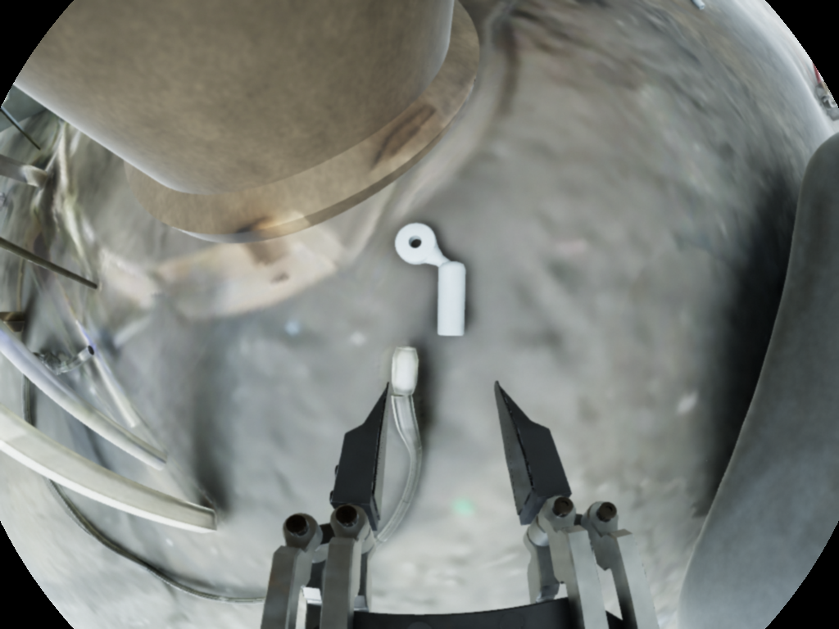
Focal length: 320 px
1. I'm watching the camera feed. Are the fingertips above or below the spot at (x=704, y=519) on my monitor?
Above
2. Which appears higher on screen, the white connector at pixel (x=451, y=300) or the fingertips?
The white connector at pixel (x=451, y=300)
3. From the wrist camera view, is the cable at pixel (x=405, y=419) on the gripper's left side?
Yes
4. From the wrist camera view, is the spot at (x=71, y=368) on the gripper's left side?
Yes
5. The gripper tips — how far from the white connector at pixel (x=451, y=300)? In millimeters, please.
52
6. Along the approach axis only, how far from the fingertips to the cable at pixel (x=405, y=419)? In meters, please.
0.016
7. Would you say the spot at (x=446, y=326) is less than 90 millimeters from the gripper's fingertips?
Yes
